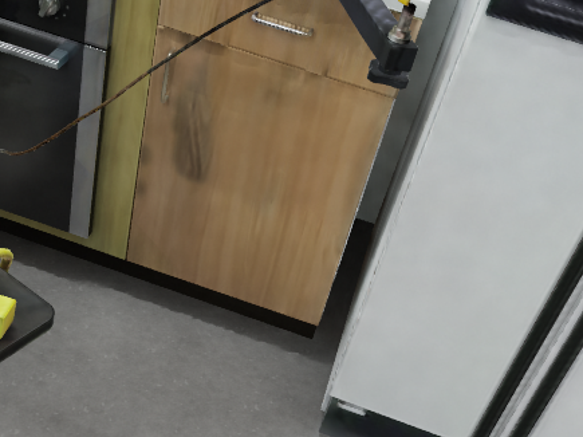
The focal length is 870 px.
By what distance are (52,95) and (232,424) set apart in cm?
75.7

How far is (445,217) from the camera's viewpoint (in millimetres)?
1436

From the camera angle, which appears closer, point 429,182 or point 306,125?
point 429,182

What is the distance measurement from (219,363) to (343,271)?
498 millimetres

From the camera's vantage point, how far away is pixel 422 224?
4.768 feet

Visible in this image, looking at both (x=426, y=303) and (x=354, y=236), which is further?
(x=354, y=236)

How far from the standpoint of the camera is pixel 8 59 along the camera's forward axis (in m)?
1.671

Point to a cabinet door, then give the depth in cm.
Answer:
(292,148), 165.9 cm

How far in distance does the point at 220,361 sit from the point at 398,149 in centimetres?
77.2

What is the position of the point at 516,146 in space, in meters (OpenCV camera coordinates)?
(0.341, -0.108, 1.342)

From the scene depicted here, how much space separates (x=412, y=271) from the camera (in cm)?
150.8

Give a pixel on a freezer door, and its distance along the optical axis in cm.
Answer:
[574, 105], 128.7 cm

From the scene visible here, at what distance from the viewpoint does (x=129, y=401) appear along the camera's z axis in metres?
1.757

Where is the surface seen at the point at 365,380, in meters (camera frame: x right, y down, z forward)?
(0.141, 0.310, 1.665)

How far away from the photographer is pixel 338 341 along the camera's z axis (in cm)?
204.2

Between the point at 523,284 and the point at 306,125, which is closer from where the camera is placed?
the point at 523,284

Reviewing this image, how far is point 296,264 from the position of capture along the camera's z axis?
181.0 cm

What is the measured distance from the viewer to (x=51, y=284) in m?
1.973

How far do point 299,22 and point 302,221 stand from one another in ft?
1.376
